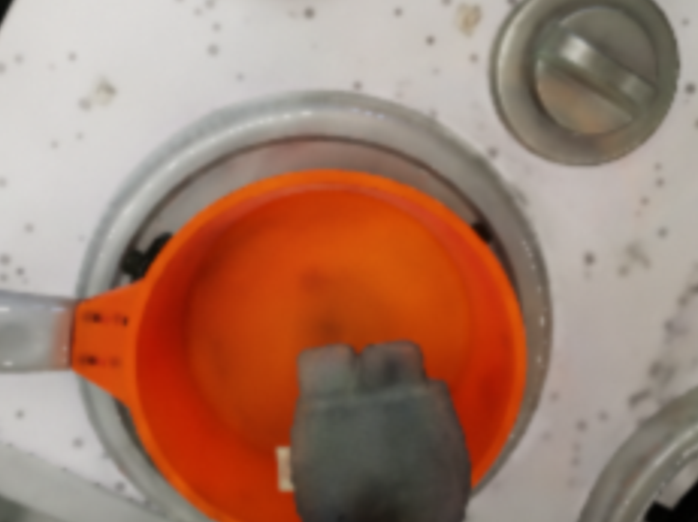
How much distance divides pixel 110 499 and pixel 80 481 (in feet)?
0.033

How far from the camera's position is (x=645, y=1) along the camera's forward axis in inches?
7.38

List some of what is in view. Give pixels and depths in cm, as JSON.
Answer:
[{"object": "orange pot", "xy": [164, 330], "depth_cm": 17.7}, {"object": "grey mouse toy", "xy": [358, 432], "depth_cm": 13.1}]

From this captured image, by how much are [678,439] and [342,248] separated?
0.380 ft

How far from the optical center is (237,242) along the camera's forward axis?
184mm

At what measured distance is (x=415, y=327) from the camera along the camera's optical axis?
0.191m

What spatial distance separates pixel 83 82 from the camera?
193mm

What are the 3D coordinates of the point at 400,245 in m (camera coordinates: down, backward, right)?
(-0.005, -0.185, 0.013)

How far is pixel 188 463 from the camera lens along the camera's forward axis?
17.7cm

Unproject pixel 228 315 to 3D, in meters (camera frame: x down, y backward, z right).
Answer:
(0.013, -0.189, -0.030)

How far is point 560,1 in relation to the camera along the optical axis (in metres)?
0.187

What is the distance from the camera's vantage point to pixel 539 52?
0.597ft

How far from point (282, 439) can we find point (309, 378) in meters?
0.068

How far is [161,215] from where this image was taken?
0.196 meters

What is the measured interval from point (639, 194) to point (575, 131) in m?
0.033
